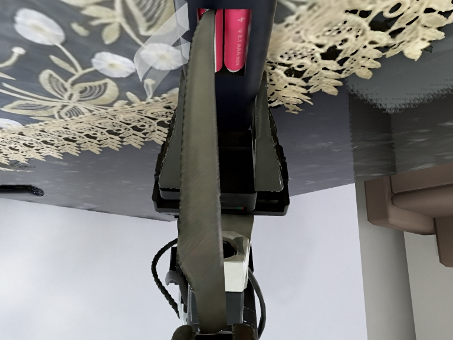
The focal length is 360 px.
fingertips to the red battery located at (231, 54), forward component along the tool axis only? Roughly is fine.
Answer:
11 cm
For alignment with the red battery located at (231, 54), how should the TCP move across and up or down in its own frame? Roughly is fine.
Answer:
1 cm to the right, then 5 cm up
